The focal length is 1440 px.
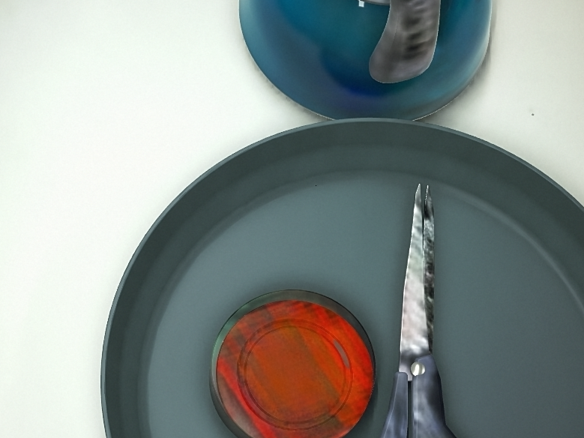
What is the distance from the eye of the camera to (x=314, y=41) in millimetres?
674

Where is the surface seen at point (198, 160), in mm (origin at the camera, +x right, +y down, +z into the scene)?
(-45, -29, 700)

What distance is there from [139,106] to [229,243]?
3.35 inches

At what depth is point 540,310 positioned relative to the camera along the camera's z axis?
26.81 inches

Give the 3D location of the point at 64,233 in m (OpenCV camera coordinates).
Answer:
(-0.107, 0.007, 0.680)

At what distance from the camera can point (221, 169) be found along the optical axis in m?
0.666

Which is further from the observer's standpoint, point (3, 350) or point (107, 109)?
point (107, 109)

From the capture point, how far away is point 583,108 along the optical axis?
2.390 ft

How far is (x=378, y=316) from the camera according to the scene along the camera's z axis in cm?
67.3

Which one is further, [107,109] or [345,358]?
[107,109]

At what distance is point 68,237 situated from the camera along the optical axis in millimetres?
679

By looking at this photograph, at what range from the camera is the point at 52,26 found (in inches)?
28.40

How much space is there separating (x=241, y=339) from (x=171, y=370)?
3.9cm

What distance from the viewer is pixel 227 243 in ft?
2.234

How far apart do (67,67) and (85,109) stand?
0.98 inches

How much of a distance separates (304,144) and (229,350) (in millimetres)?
109

